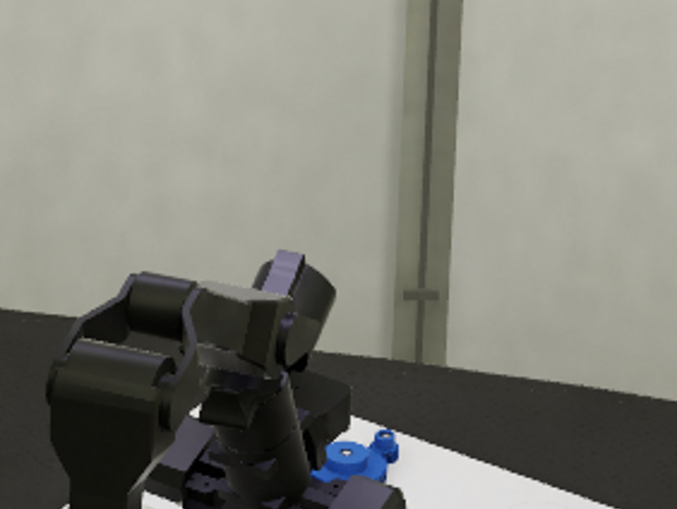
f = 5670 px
> Not the pixel distance, the real one: how far is the surface at (x=351, y=370) from the surface at (x=634, y=493)?
[A] 0.5 ft
[B] 0.9 ft
[B] 0.9 ft
> Not the pixel distance, the real one: how far is the surface at (x=421, y=438) from the surface at (x=66, y=498)?
[A] 0.3 ft
[B] 0.9 ft
[C] 0.2 ft
[D] 0.5 ft
[B] 0.9 ft
> Not the pixel distance, the real one: how far is the surface at (x=178, y=476) from the surface at (x=558, y=435)?
[A] 4.1 ft
[B] 2.5 ft
[C] 1.5 ft
[D] 0.9 ft
[C] 1.5 ft
> Find the depth of the surface at (x=66, y=498).
[A] 13.6 ft
[B] 6.8 ft
[A] 13.6 ft
> Work out how far the surface at (x=178, y=476) is from the camera's viewpoint.
[A] 23.0 ft
[B] 4.0 ft
[C] 7.2 ft
[D] 12.9 ft
[D] 12.9 ft
